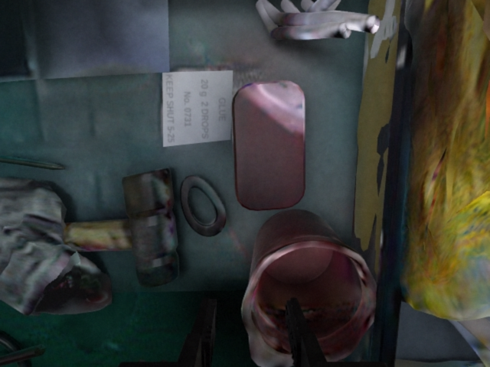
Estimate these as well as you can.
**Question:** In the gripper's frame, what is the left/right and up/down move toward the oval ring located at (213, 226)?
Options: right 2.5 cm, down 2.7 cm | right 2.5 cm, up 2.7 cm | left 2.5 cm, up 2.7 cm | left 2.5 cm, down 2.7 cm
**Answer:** left 2.5 cm, up 2.7 cm

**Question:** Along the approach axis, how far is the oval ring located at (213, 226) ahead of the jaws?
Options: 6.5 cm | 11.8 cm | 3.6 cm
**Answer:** 6.5 cm

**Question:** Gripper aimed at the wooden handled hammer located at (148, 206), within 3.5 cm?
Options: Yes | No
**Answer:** No

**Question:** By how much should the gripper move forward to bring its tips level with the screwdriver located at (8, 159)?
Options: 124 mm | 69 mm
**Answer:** 69 mm

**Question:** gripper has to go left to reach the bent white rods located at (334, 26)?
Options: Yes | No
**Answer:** No

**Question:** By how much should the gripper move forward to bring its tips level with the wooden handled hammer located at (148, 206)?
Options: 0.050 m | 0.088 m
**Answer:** 0.050 m

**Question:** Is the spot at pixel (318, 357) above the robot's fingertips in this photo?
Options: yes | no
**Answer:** no

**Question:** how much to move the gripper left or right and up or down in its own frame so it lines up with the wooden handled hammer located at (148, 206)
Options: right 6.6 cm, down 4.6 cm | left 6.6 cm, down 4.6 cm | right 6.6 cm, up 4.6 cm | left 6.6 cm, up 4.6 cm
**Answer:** left 6.6 cm, up 4.6 cm

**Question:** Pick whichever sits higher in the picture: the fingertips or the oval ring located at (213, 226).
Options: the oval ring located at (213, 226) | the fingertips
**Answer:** the oval ring located at (213, 226)

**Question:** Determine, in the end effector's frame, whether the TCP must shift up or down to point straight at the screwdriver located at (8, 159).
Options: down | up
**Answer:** up

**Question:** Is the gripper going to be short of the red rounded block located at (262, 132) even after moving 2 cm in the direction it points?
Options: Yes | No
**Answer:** Yes

